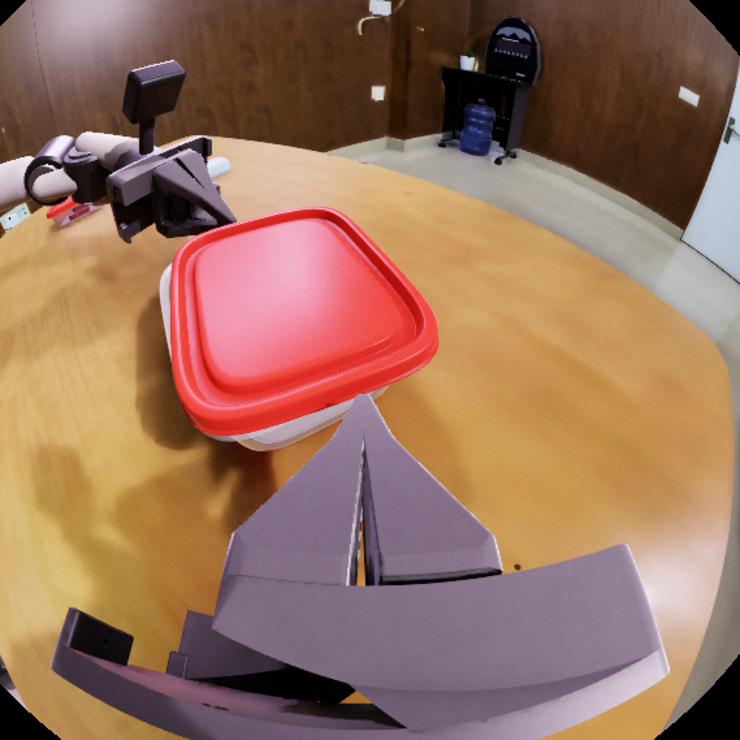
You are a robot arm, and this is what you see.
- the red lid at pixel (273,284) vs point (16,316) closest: the red lid at pixel (273,284)
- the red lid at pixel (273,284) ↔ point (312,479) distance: 120 millimeters
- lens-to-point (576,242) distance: 1238 millimeters
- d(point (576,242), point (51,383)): 1697 millimeters
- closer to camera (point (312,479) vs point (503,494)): point (312,479)
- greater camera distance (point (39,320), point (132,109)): point (39,320)
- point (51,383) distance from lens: 178 millimeters
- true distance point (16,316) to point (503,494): 494 millimeters
